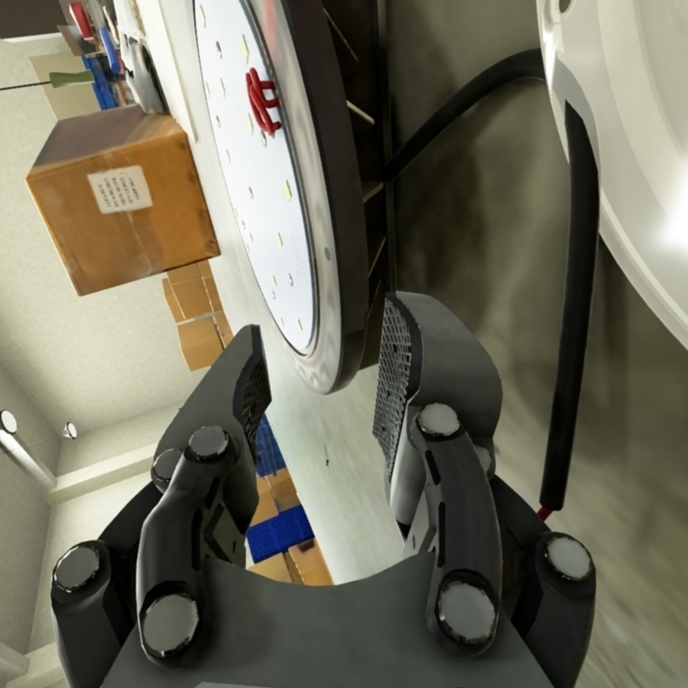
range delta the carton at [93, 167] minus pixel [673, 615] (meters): 0.731
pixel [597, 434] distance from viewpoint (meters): 0.107
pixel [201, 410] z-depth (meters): 0.096
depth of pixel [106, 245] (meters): 0.897
